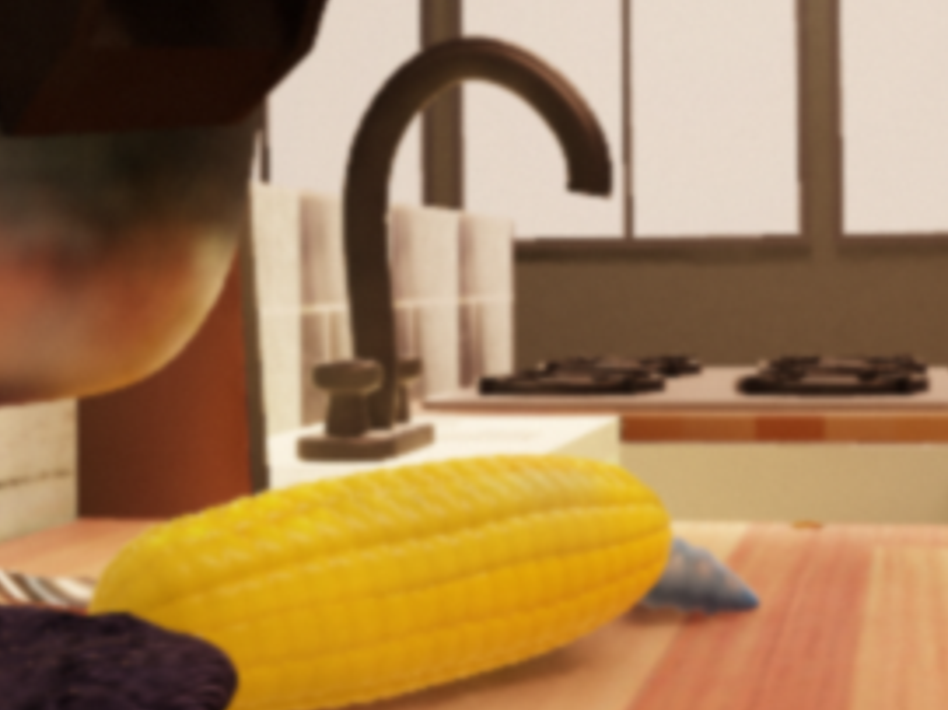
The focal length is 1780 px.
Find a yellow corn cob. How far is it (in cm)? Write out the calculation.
Location: (407, 547)
Endpoints: (360, 472), (404, 691)
Size in pixels = sqrt((404 - 360)^2 + (691 - 472)^2) = 223 px
Real size: about 3.1 cm
Depth = focal length * real size / size in pixels = 1780 * 3.1 / 223 = 24.7 cm
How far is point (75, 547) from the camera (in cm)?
39.8
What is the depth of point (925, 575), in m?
0.348
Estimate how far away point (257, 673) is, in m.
0.228
